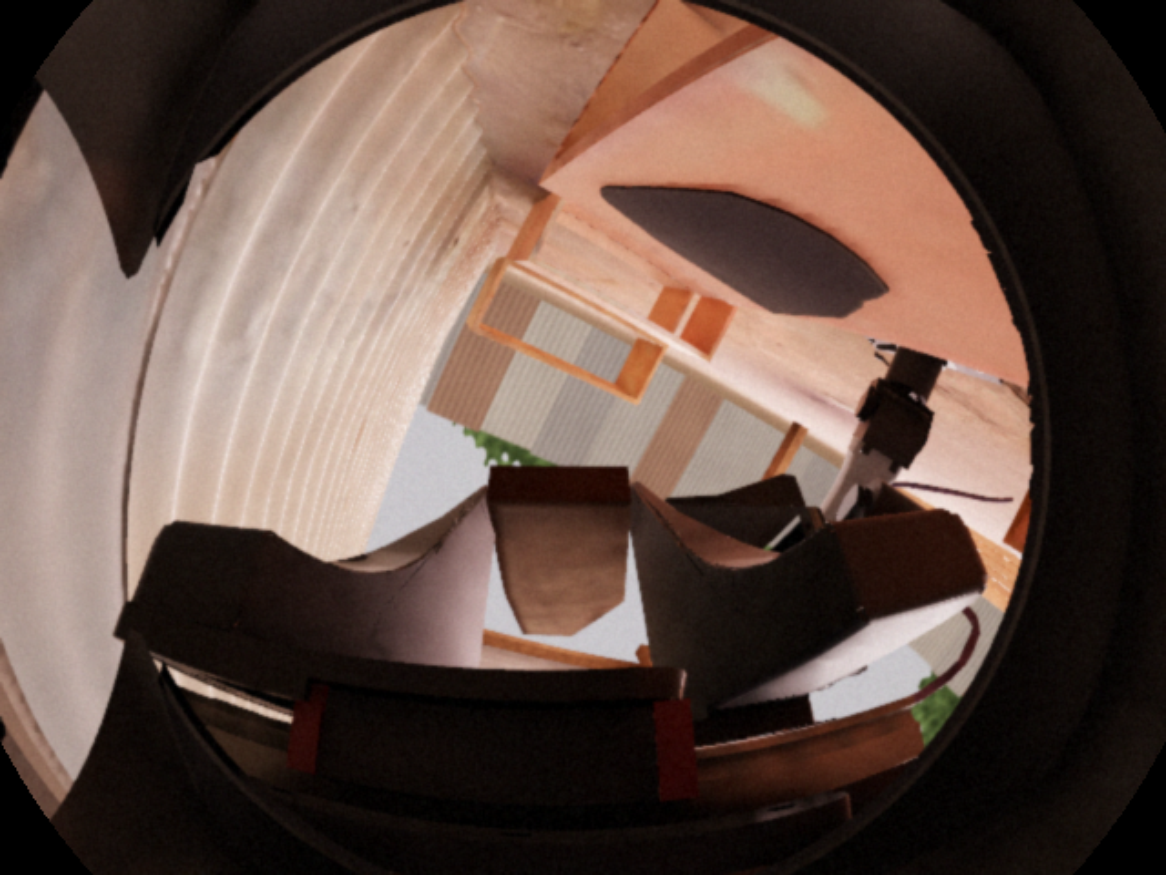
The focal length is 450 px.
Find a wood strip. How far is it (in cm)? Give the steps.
Pixel: (554, 580)
Edge pixels: (495, 550), (628, 550)
Size in the image = 628 − 495 = 133 px
Actual size ≈ 4.8 cm
Depth = focal length × actual size / size in the image = 450 × 4.8 / 133 = 16.2 cm
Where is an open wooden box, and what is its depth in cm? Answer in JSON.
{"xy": [625, 383], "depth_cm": 103.8}
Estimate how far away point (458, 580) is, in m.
0.103
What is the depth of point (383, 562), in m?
0.075
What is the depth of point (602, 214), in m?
0.198
